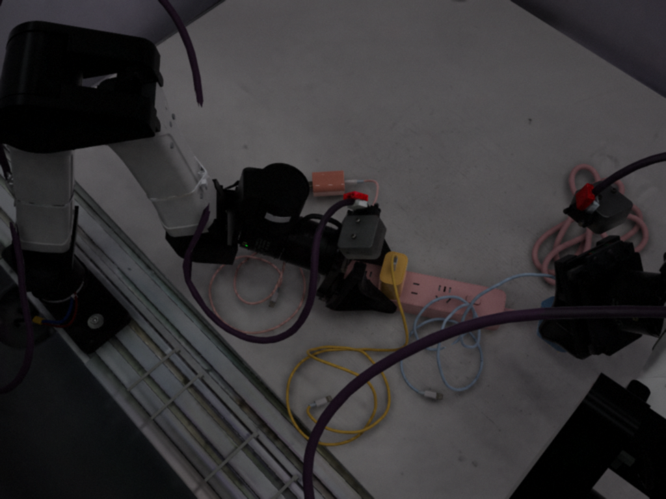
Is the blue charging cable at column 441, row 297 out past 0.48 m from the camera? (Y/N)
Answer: Y
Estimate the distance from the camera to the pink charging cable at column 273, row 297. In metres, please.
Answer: 0.875
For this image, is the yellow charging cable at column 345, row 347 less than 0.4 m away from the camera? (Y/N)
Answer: N
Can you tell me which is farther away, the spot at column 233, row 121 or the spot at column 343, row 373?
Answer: spot at column 233, row 121
